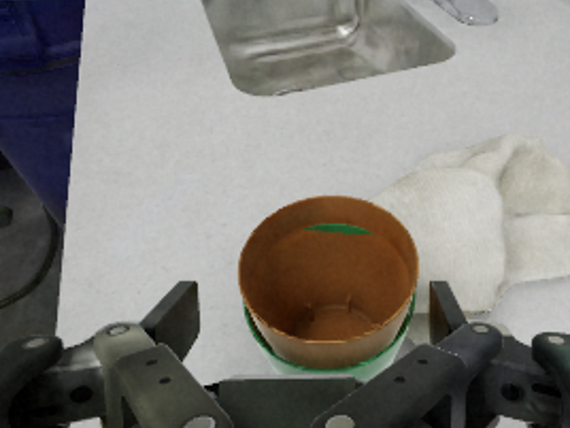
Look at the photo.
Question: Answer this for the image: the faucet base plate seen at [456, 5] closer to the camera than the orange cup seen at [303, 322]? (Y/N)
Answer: N

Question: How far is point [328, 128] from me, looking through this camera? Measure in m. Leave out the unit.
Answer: 0.421

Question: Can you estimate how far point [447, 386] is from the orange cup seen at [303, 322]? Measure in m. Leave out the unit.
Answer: 0.170

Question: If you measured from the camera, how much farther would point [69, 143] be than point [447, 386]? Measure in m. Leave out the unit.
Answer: 1.062

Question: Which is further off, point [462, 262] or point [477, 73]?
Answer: point [477, 73]

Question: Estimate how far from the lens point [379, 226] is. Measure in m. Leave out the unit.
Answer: 0.223

